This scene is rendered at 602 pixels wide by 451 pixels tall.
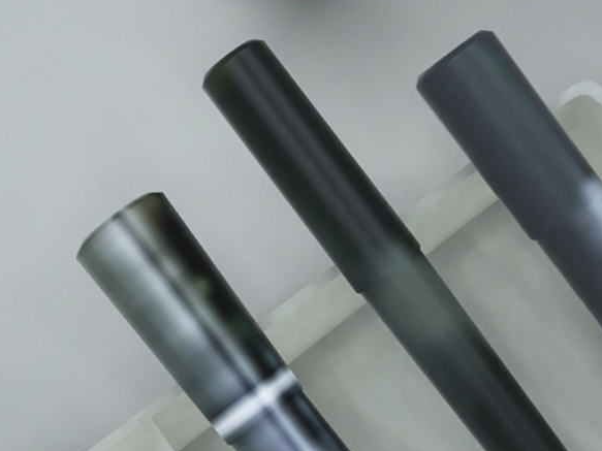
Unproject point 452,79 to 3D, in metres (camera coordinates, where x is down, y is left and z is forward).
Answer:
(-0.025, -0.026, 0.317)

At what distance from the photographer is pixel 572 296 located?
352 mm

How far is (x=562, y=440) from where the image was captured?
1.121 feet

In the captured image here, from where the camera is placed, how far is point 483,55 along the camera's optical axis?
1.040ft

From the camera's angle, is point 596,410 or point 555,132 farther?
point 596,410

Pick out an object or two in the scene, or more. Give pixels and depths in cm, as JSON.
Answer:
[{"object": "short grey marker", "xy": [514, 117], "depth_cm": 31.7}, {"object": "thick black marker", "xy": [218, 348], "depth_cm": 31.0}, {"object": "slim black pen", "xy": [525, 433], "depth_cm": 31.7}]

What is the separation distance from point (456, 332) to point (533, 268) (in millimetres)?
43

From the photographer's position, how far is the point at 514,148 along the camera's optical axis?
317 millimetres

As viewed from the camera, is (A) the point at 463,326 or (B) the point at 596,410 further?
(B) the point at 596,410

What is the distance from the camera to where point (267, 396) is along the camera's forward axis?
0.31 m

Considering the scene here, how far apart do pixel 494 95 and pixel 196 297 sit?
0.06 metres

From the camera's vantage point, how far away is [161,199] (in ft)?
1.04

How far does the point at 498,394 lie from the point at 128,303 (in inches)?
2.55

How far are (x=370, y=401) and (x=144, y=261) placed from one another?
63mm

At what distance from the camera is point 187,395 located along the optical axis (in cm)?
32.9

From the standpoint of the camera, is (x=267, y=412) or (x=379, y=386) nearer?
(x=267, y=412)

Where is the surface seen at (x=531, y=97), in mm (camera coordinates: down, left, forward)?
(-22, -40, 319)

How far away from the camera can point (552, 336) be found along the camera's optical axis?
1.147 feet
